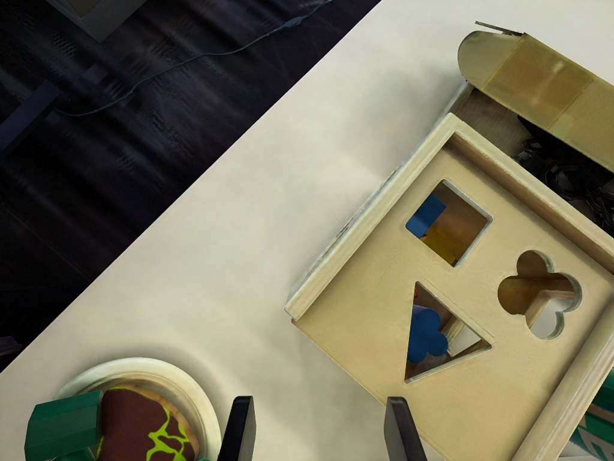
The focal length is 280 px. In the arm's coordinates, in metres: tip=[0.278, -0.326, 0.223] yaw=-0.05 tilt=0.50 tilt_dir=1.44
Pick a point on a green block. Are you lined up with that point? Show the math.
Green block: pixel (47, 440)
Going straight down, the gripper lands at: (305, 331)
Gap right in the picture: about -0.183 m
Gap up in the picture: about -0.063 m
Picture right, in the arm's axes = (cos(yaw), sin(yaw)) = (cos(-0.05), sin(-0.05)) = (0.999, -0.050)
Picture up, in the arm's axes = (-sin(yaw), cos(yaw)) = (0.050, 0.999)
Move = gap right * picture right + gap up * picture up = -0.183 * (0.999, -0.050) + (-0.063) * (0.050, 0.999) = (-0.186, -0.054) m
Target = tip + move = (0.278, -0.326) + (-0.186, -0.054) = (0.092, -0.380) m
Length of the move = sqrt((-0.186)^2 + (-0.054)^2) = 0.194 m
Lined up (within 0.02 m)? 0.194 >= 0.02, so no
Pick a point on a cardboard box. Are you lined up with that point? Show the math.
Cardboard box: pixel (541, 98)
Going straight down, the gripper lands at: (305, 331)
Gap right in the picture: about 0.158 m
Gap up in the picture: about 0.172 m
Picture right, in the arm's axes = (cos(yaw), sin(yaw)) = (cos(-0.05), sin(-0.05)) = (0.999, -0.050)
Picture up, in the arm's axes = (-sin(yaw), cos(yaw)) = (0.050, 0.999)
Move = gap right * picture right + gap up * picture up = 0.158 * (0.999, -0.050) + 0.172 * (0.050, 0.999) = (0.166, 0.164) m
Target = tip + move = (0.278, -0.326) + (0.166, 0.164) = (0.444, -0.162) m
Length of the move = sqrt(0.166^2 + 0.164^2) = 0.233 m
Lined up (within 0.02 m)? 0.233 >= 0.02, so no
